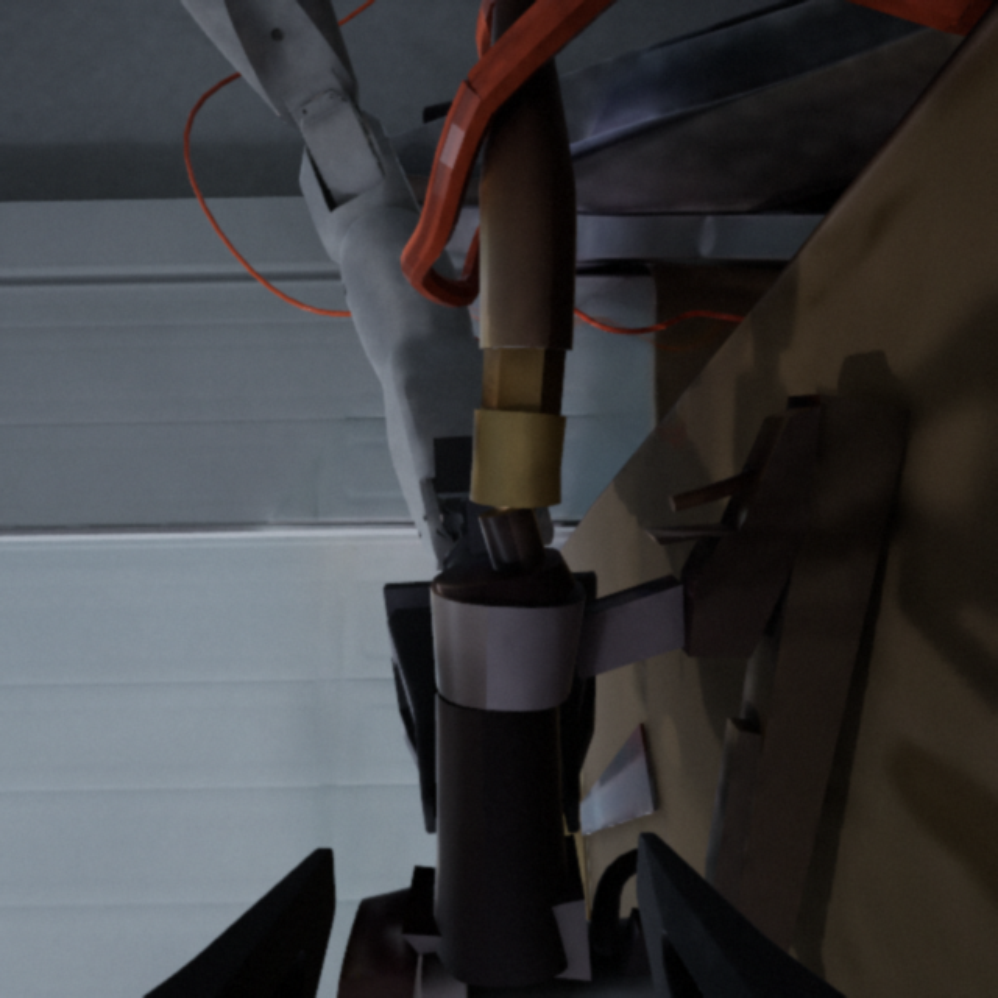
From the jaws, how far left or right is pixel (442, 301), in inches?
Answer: left by 0.7
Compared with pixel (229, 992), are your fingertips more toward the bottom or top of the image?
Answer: top
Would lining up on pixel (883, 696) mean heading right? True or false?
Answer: true
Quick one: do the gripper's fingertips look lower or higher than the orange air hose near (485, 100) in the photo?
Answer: lower
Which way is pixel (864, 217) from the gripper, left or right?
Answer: right
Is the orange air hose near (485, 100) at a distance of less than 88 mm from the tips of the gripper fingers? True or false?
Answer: false
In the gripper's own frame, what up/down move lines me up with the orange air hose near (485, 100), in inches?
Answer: up by 6.2
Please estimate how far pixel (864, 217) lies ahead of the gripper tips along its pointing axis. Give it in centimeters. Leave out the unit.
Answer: 7.1
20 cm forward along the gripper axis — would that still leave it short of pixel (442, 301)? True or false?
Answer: false
